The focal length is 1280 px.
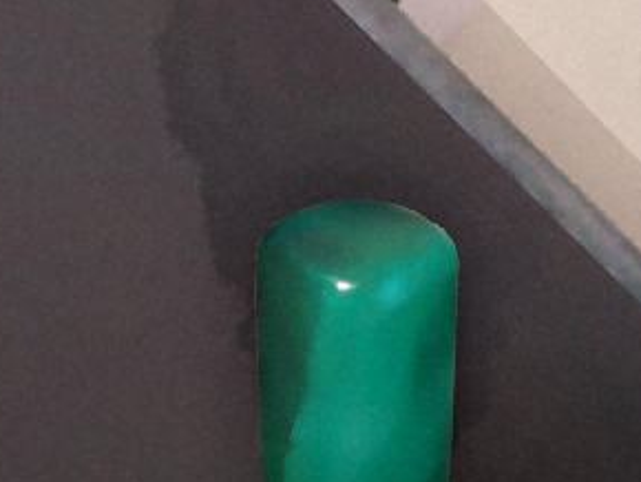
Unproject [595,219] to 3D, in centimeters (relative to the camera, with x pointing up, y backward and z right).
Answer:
(0.3, -15.9, 3.4)

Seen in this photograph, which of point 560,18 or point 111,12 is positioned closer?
point 111,12

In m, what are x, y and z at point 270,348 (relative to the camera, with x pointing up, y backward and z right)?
(-0.012, -0.139, -0.005)

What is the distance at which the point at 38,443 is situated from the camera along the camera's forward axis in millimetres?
176

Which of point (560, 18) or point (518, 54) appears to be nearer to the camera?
point (518, 54)

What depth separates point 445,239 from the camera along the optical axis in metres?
0.137

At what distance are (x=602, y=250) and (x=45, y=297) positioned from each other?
71 mm

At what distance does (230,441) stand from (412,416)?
43mm

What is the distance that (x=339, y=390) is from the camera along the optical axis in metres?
0.134

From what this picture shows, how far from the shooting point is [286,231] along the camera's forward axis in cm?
13.7

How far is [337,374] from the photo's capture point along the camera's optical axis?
133 mm

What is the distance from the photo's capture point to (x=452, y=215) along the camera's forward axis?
6.23 inches

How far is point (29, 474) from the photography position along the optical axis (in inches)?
7.01

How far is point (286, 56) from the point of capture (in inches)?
5.96

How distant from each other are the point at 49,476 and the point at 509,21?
86.5 centimetres

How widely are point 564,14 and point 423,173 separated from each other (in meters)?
0.872

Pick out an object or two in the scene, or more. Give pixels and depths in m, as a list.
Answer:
- green handled screwdriver (361, 474): 0.138 m

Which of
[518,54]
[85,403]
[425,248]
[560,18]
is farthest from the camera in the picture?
[560,18]
